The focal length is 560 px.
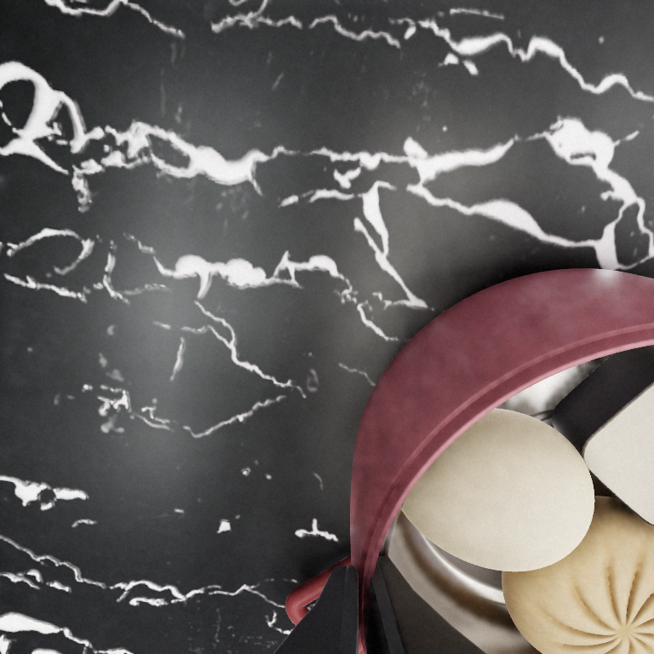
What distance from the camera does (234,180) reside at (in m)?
0.172

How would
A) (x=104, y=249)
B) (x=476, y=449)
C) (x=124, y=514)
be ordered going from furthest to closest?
1. (x=124, y=514)
2. (x=104, y=249)
3. (x=476, y=449)

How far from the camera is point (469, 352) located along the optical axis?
0.139 meters

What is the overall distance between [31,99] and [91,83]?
1.9cm

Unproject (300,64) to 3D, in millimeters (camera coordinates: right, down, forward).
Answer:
(-8, -76, 162)

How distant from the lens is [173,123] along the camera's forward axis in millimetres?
168

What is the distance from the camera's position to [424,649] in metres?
0.101

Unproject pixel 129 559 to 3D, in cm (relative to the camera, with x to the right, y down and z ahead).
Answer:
(-7.6, 9.0, 21.5)

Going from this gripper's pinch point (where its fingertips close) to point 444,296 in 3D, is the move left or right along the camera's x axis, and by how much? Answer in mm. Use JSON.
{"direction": "right", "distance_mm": 28}

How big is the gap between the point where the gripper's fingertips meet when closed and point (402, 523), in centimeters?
5.3

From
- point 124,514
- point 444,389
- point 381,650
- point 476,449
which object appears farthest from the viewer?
point 124,514

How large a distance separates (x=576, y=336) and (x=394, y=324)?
0.235ft

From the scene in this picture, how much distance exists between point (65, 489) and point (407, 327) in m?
0.139

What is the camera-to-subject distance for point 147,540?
0.212 m

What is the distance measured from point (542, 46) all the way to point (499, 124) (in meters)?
0.023

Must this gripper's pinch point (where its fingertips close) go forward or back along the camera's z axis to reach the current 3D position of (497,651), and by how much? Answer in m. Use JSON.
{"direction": "forward", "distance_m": 0.046}

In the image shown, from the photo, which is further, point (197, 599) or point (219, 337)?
point (197, 599)

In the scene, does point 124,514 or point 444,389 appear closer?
point 444,389

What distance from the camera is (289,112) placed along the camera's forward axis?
0.166 metres

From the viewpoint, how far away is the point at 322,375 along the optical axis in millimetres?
191

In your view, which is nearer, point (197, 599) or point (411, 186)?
point (411, 186)

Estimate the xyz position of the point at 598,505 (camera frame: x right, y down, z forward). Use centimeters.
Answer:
(8.6, 5.6, 17.6)

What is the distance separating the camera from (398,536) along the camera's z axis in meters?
0.194

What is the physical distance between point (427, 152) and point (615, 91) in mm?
56

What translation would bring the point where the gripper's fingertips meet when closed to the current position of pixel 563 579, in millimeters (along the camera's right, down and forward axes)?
(62, 0, 22)

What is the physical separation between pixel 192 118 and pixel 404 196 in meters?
0.068

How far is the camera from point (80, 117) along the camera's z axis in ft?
0.551
